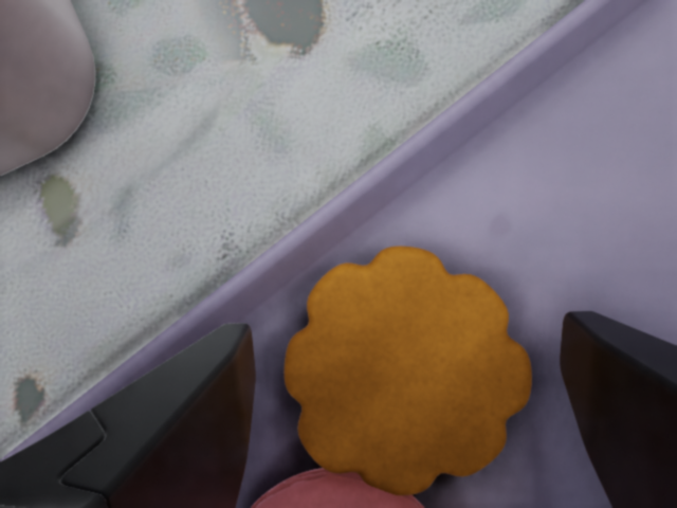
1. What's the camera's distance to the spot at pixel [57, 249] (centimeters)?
approx. 13.5 centimeters
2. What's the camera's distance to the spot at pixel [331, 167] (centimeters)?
approx. 13.4 centimeters
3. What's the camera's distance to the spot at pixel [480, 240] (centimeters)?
approx. 12.9 centimeters
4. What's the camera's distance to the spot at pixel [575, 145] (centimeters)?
approx. 13.0 centimeters
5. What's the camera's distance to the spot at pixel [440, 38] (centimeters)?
approx. 13.6 centimeters
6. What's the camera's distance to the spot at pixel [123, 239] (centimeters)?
approx. 13.5 centimeters
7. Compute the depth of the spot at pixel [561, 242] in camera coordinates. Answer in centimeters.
approx. 12.9 centimeters
